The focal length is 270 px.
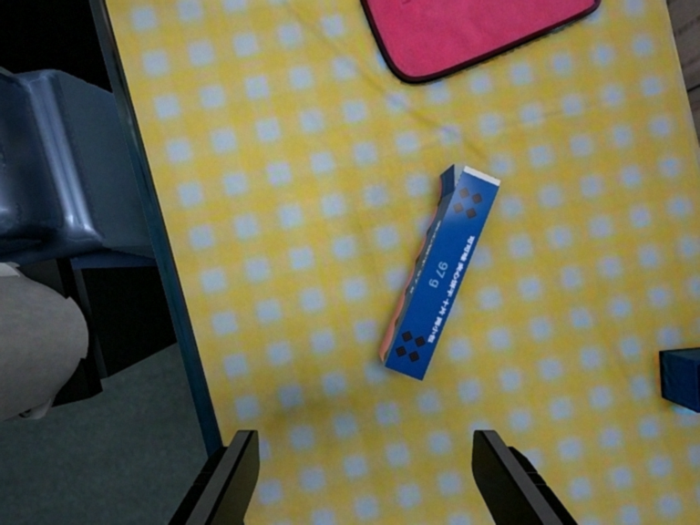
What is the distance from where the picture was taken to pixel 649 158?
360 mm

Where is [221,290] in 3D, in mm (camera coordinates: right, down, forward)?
(-162, 35, 337)

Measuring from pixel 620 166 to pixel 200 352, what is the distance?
60.0cm

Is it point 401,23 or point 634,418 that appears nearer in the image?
point 401,23

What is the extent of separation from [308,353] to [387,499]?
0.715 feet

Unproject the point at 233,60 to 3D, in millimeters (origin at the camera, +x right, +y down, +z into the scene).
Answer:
(-146, -253, 335)

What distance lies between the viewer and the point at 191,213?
0.335 m

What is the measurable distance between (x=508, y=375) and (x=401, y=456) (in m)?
0.176

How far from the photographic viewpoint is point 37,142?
1.178 feet

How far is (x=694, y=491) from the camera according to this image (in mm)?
366

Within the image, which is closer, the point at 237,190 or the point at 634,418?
the point at 237,190

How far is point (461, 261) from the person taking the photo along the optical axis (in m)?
0.302

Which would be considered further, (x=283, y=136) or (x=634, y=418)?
(x=634, y=418)

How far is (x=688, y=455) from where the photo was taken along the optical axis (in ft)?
1.199

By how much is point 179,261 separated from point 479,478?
361mm

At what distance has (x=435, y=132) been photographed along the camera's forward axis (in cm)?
34.7

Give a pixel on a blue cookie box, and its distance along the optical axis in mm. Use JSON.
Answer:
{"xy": [467, 206], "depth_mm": 302}

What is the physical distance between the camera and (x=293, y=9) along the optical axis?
0.338 metres
